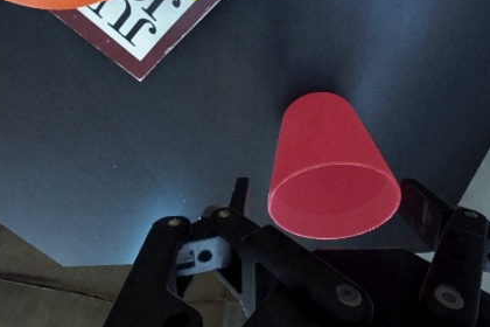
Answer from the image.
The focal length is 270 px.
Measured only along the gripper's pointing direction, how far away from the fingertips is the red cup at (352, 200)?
1.9 cm
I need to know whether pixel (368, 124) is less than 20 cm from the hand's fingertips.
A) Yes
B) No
A
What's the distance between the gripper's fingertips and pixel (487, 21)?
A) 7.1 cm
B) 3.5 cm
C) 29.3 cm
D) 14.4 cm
D
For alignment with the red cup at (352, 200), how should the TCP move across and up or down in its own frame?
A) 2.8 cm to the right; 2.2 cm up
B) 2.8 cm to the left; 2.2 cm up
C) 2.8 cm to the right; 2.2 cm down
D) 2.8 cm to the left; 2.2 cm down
C
